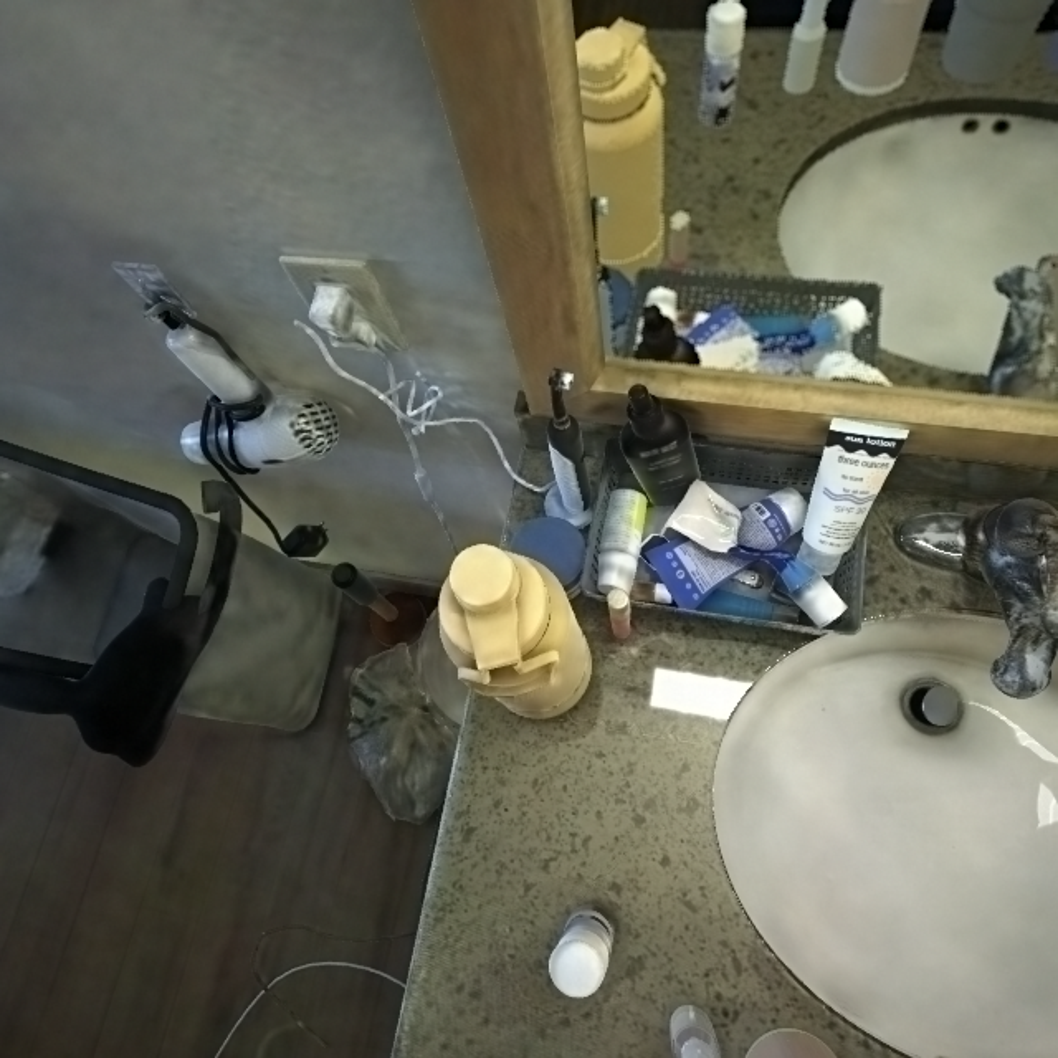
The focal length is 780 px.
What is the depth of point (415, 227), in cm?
53.6
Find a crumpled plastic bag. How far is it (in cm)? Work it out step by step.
Position in the image: (382, 708)
Edges: (360, 666), (436, 809)
Size in pixels = sqrt((436 - 360)**2 + (809 - 666)**2) = 162 px
Actual size ~ 30.4 cm
Depth = focal length * actual size / size in pixels = 780 * 30.4 / 162 = 146.4 cm
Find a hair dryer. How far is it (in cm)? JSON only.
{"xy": [242, 425], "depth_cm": 80.7}
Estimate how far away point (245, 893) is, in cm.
147.7
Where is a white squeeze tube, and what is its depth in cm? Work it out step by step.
Position in the image: (858, 455)
Edges: (835, 553), (870, 425)
Size in pixels = sqrt((870 - 835)**2 + (553 - 425)**2) = 133 px
Actual size ~ 11.2 cm
Depth = focal length * actual size / size in pixels = 780 * 11.2 / 133 = 65.7 cm
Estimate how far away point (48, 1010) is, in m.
1.46
